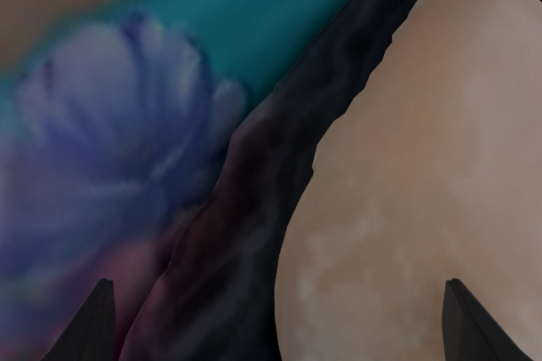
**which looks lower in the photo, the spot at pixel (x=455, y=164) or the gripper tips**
The gripper tips

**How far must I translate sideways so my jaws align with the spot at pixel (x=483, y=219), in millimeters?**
Right 54 millimeters

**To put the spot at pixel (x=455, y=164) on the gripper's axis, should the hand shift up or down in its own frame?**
Up

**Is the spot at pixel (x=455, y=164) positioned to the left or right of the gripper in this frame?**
Right

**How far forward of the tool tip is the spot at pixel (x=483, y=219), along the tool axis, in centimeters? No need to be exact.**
3 centimeters

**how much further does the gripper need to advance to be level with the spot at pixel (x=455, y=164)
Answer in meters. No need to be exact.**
0.04 meters

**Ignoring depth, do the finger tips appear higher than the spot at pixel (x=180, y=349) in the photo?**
Yes

